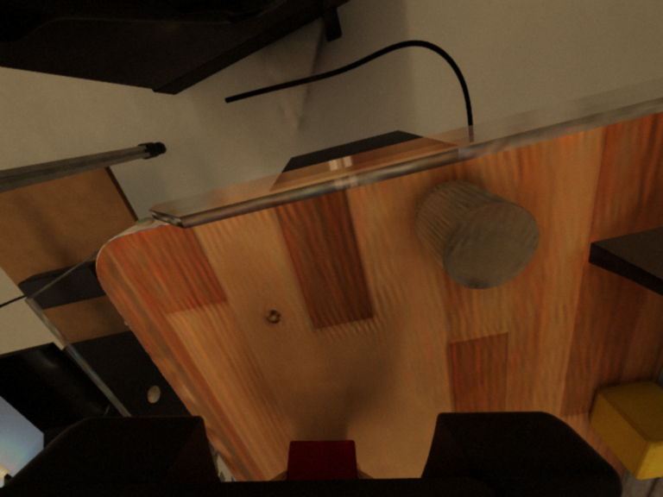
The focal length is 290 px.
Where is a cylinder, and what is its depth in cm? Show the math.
Pixel: (459, 233)
Edge pixels: (453, 280), (493, 193)
Span in pixels = √((493 - 453)² + (280 - 193)²) = 96 px
Actual span ≈ 2.8 cm
Distance = focal length × actual span / span in pixels = 290 × 2.8 / 96 = 8.5 cm
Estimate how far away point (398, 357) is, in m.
0.140
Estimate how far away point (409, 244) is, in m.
0.114
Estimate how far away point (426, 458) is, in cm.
17.7
